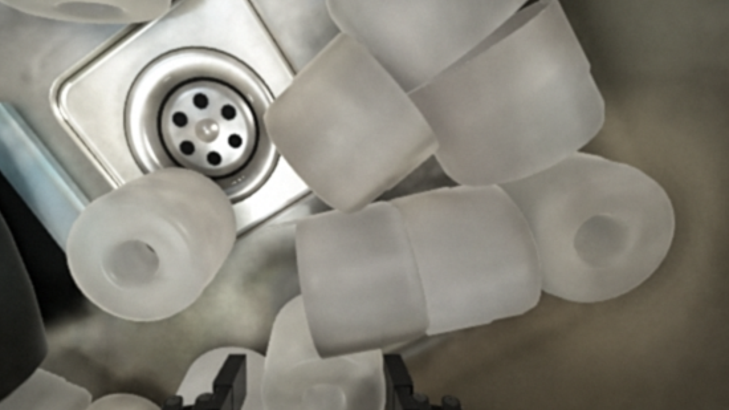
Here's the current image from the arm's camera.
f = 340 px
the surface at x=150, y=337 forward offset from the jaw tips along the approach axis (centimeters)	3.4
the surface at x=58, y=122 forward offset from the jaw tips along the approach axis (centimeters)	1.2
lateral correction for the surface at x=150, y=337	left
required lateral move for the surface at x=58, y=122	left
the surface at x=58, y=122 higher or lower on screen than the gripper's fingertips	higher
